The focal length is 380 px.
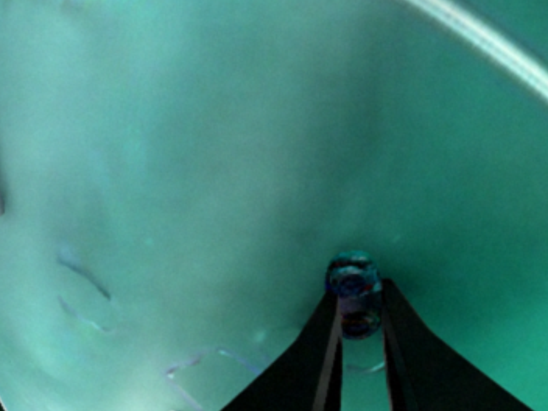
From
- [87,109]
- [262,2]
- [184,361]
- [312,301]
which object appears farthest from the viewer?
[184,361]

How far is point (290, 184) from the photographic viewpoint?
0.095m

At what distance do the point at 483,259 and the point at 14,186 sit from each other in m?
0.158

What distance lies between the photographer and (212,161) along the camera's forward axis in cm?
9.6

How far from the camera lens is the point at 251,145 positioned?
9.2cm

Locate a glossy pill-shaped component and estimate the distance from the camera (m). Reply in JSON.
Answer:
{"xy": [357, 268], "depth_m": 0.098}

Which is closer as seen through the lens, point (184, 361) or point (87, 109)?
point (87, 109)

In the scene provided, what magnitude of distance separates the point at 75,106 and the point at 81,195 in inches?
1.13

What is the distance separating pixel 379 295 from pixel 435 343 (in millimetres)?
39

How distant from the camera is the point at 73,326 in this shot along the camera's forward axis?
0.153 meters

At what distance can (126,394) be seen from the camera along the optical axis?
0.180m

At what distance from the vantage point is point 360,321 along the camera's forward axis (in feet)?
0.365

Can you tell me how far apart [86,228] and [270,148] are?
0.235 ft

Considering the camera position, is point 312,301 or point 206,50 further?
point 312,301

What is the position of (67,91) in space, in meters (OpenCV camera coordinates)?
(-0.060, -0.029, 0.093)

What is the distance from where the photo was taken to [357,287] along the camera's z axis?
0.104 meters

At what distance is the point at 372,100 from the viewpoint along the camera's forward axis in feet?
0.264

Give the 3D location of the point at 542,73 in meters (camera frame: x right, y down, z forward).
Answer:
(0.062, -0.030, 0.068)
